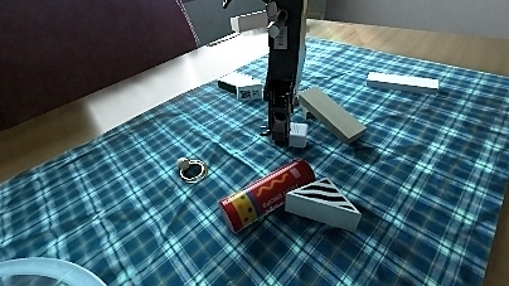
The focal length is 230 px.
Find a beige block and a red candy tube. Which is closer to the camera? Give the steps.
Beige block: pixel (324, 103), depth ≈ 29.7 cm
Red candy tube: pixel (238, 204), depth ≈ 19.1 cm
Depths: 19.1 < 29.7
Closer: red candy tube
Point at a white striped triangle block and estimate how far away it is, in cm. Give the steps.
Pixel: (337, 207)
Edge pixels: (318, 221), (331, 181)
Apparent span = √((331 − 318)² + (221 − 181)²) = 42 px
Real span ≈ 3.6 cm
Distance from the camera = focal length × real span ÷ apparent span = 230 × 3.6 ÷ 42 = 19.7 cm
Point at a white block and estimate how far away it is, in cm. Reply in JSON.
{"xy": [415, 86], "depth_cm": 33.4}
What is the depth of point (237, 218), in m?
0.186
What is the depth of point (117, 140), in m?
0.321
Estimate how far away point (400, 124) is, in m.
0.289
